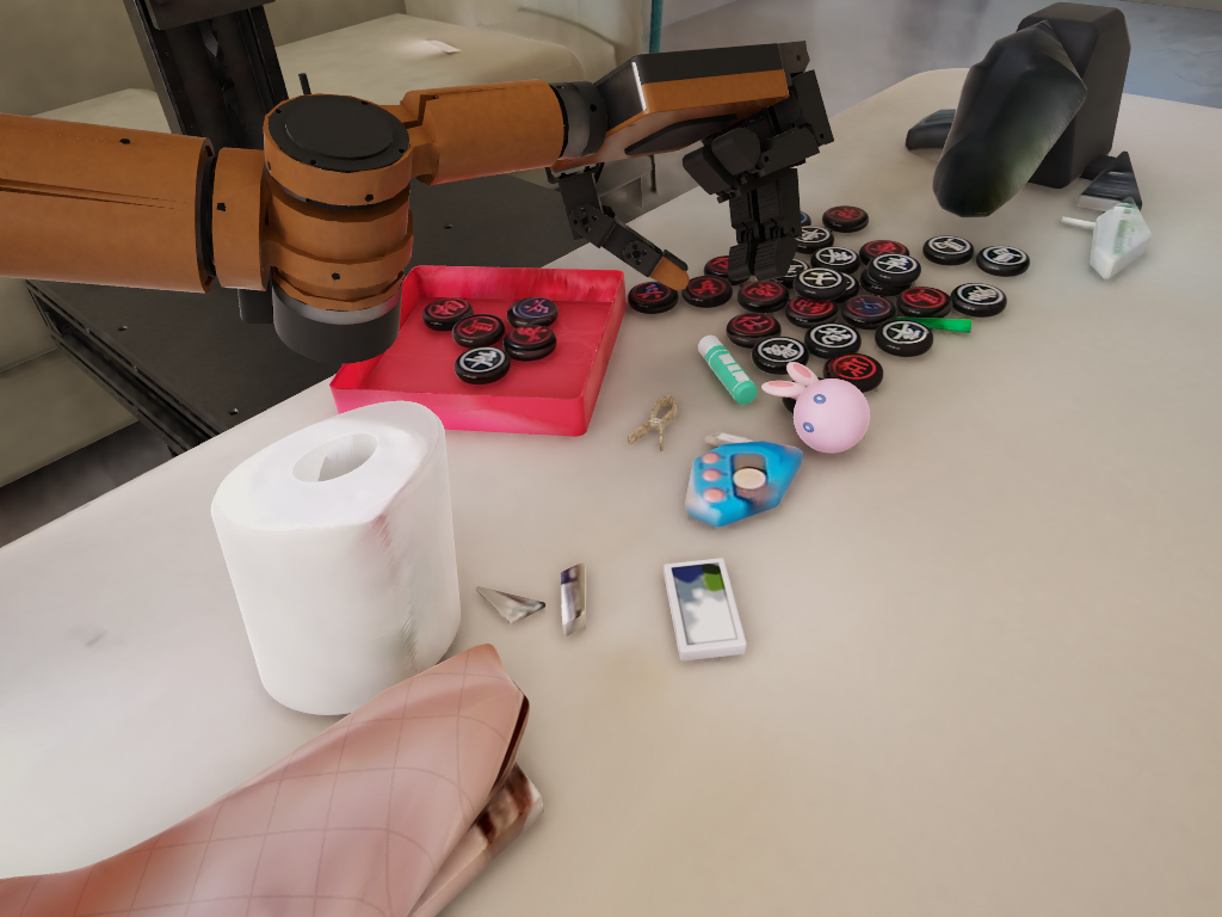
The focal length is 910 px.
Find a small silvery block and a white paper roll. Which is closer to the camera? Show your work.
Small silvery block: at (578, 586), depth: about 53.6 cm
White paper roll: at (358, 602), depth: about 44.6 cm
Depths: 44.6 < 53.6
Answer: white paper roll
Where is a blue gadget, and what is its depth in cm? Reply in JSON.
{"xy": [761, 480], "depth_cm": 59.1}
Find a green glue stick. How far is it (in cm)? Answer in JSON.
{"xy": [716, 357], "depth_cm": 70.7}
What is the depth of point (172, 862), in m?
0.372
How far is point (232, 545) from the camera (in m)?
0.429
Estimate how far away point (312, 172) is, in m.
0.467
